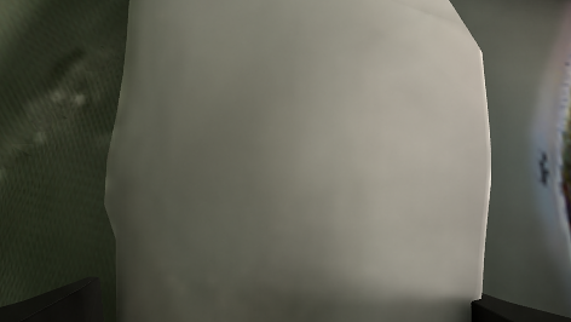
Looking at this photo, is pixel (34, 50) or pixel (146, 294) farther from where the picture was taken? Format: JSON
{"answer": "pixel (34, 50)"}
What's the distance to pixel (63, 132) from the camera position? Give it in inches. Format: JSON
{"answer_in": 9.3}
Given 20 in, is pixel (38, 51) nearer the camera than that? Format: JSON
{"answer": true}
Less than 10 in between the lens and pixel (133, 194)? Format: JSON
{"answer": true}
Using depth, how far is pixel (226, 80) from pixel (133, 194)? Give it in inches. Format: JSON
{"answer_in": 1.3}
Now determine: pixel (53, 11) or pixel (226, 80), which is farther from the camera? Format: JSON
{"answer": "pixel (53, 11)"}
